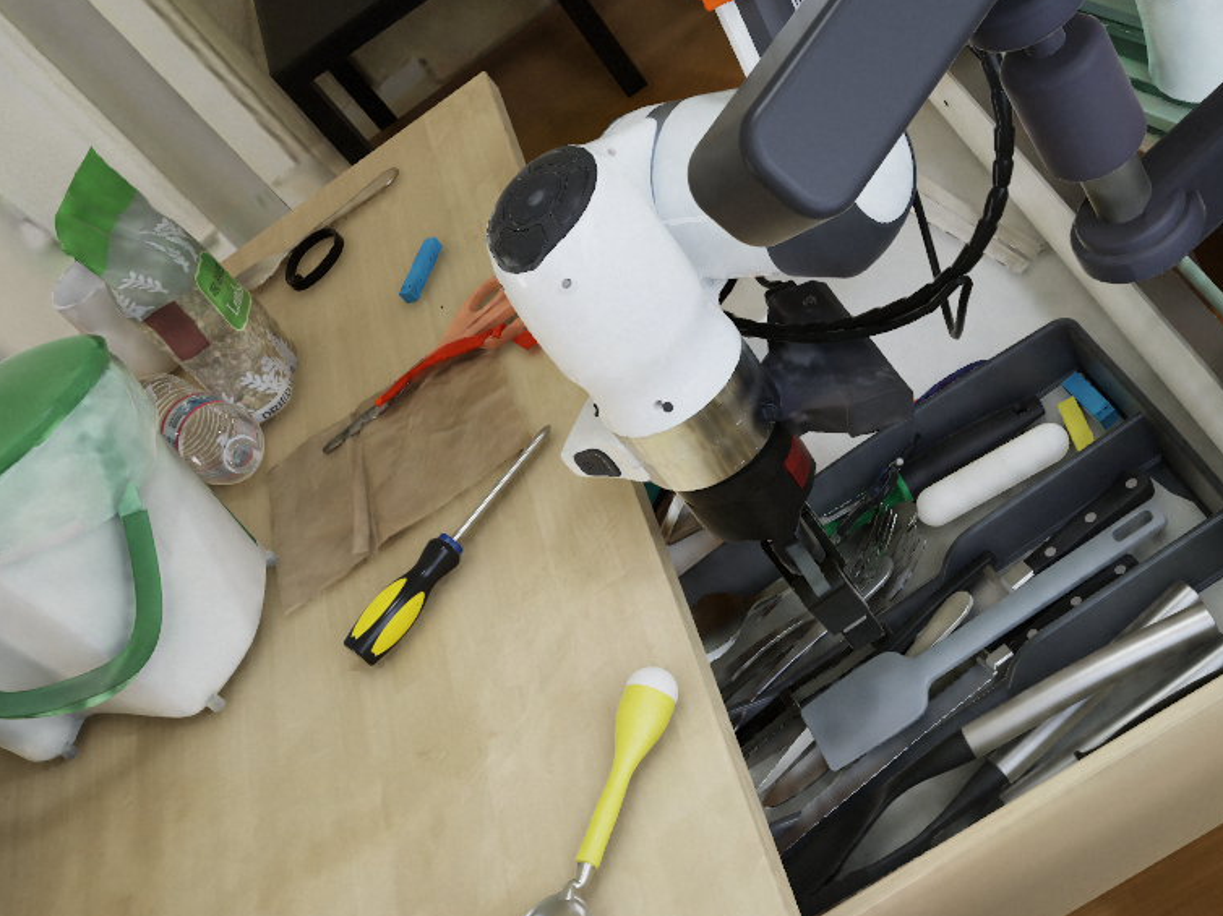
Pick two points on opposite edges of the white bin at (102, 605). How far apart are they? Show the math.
Physical size ~ 23.7 cm
Edge pixels: (98, 336), (98, 712)
Size in pixels = 712 - 336 = 376 px
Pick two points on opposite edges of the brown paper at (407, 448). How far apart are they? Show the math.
Physical size ~ 20.6 cm
Edge pixels: (274, 544), (506, 379)
Size in pixels = sqrt((506 - 274)**2 + (544 - 379)**2) = 285 px
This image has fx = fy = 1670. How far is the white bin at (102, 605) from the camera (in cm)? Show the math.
Distance = focal length * physical size / size in pixels = 1670 * 23.7 / 376 = 105.3 cm
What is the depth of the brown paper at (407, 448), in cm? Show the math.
Distance = focal length * physical size / size in pixels = 1670 * 20.6 / 285 = 120.7 cm
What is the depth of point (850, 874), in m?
0.956
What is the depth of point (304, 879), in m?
0.964
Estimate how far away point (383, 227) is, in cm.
140.5
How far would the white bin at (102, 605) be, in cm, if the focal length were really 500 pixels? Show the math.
Distance = focal length * physical size / size in pixels = 500 * 23.7 / 376 = 31.5 cm
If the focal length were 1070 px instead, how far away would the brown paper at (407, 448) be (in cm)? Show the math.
Distance = focal length * physical size / size in pixels = 1070 * 20.6 / 285 = 77.3 cm
